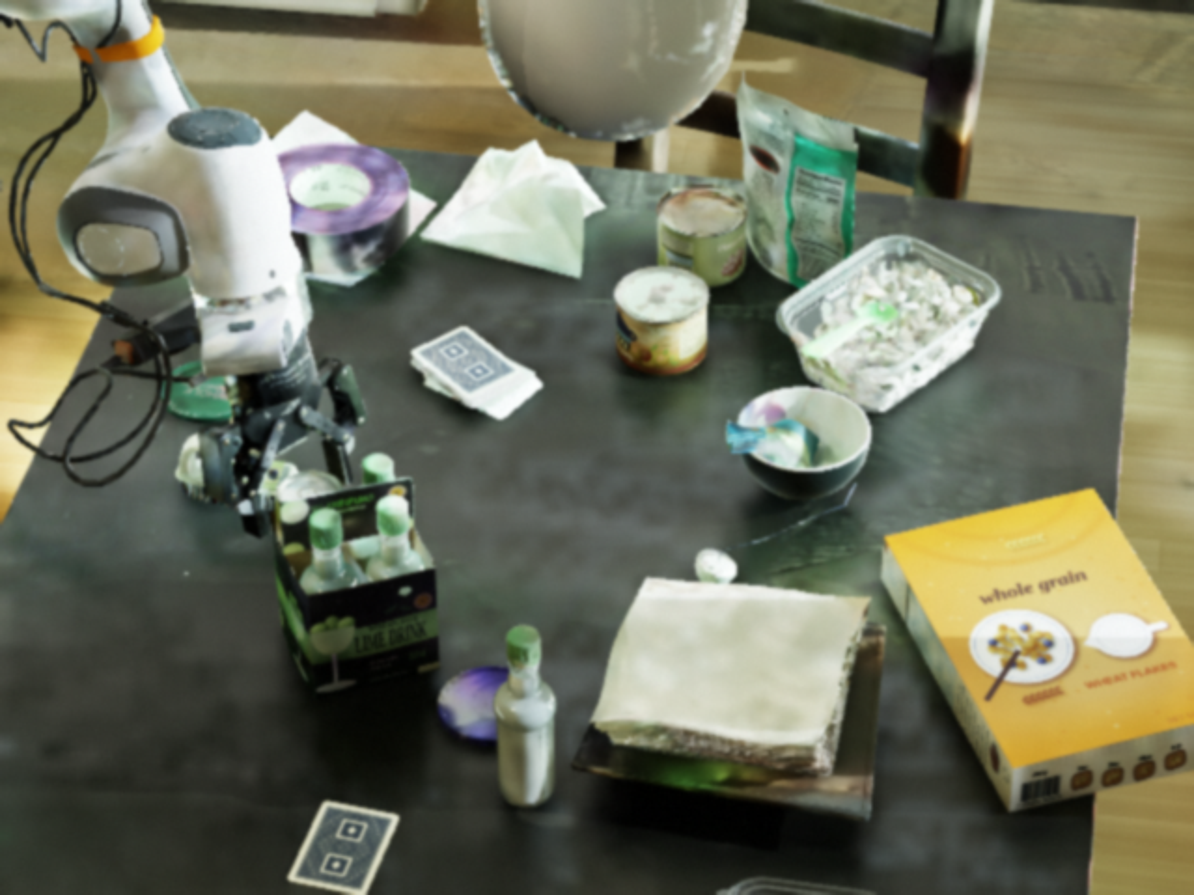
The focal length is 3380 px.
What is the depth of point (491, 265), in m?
3.208
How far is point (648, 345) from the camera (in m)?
3.056
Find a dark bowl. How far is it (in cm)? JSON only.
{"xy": [838, 461], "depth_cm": 294.9}
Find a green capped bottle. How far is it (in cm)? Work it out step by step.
Position in the image: (523, 767)
Edge pixels: (496, 734), (554, 734)
Size in the image = 554 - 496 = 58 px
Real size ~ 4.5 cm
Depth = focal length * real size / size in the image = 3380 * 4.5 / 58 = 262.2 cm
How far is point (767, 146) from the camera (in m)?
3.101
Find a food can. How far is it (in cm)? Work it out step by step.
Position in the image: (717, 250)
Edge pixels: (659, 234), (745, 234)
Size in the image = 745 - 659 = 86 px
Real size ~ 8.1 cm
Depth = focal length * real size / size in the image = 3380 * 8.1 / 86 = 318.3 cm
